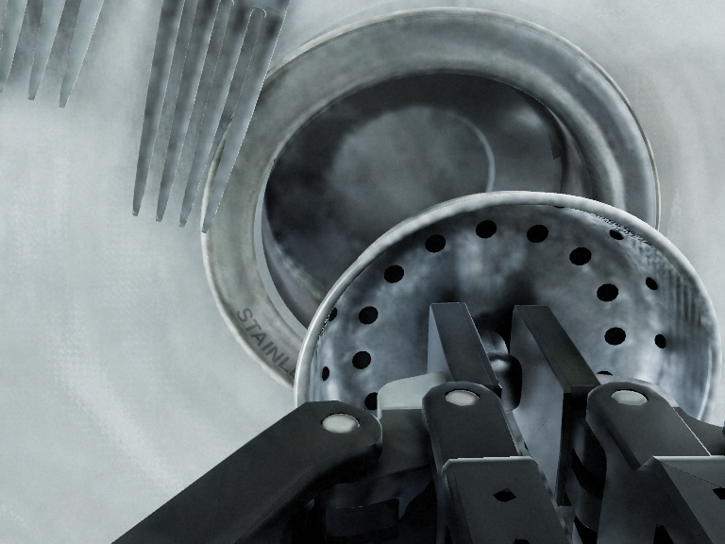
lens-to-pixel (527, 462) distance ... 10 centimeters
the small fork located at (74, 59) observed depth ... 17 centimeters
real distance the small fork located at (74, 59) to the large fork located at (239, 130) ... 4 centimeters
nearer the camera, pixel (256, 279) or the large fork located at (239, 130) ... The large fork located at (239, 130)
